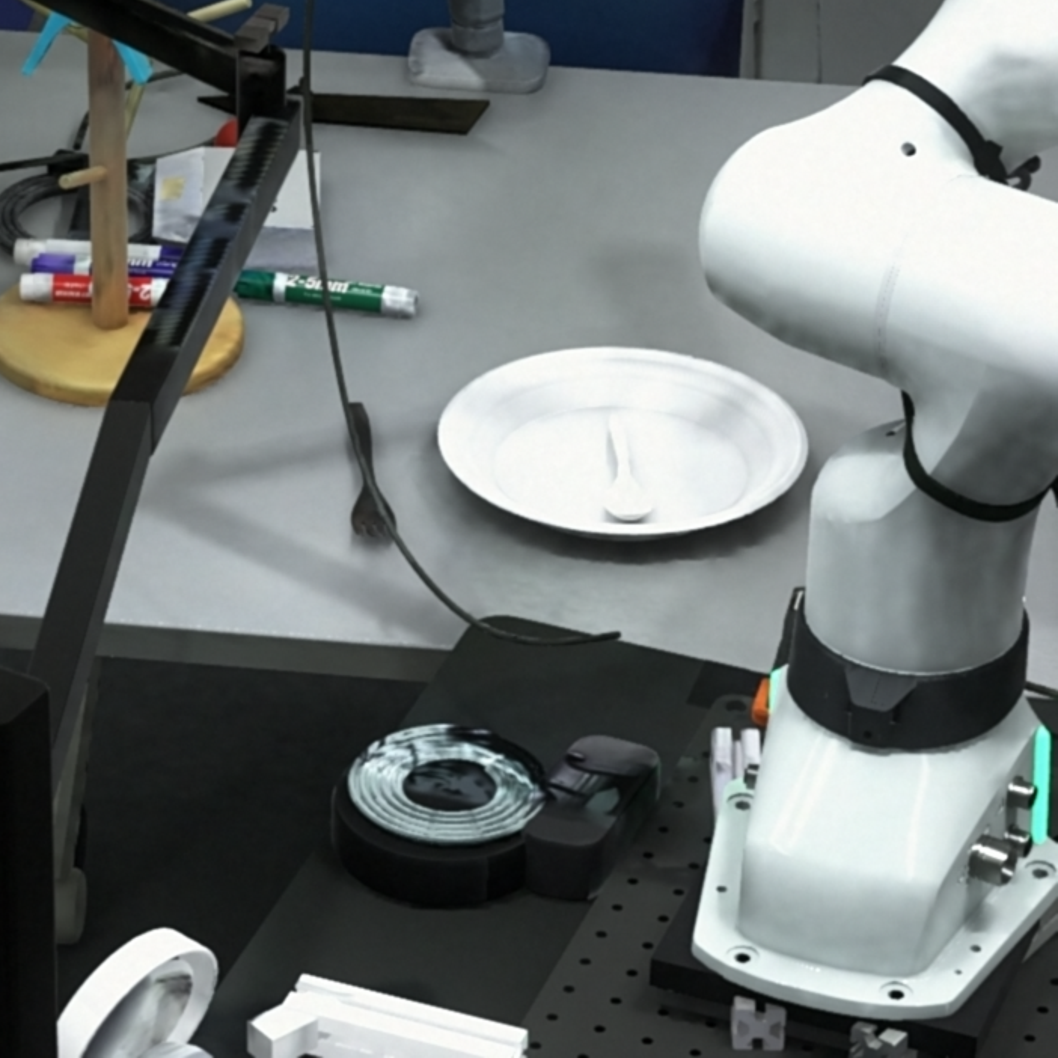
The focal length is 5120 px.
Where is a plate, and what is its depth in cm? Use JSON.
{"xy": [559, 457], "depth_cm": 319.4}
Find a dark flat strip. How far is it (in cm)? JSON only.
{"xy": [335, 112], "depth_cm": 358.8}
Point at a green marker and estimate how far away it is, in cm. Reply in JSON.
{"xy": [354, 293], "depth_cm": 334.4}
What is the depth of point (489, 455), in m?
3.187
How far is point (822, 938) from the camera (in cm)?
255.2
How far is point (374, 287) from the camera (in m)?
3.345
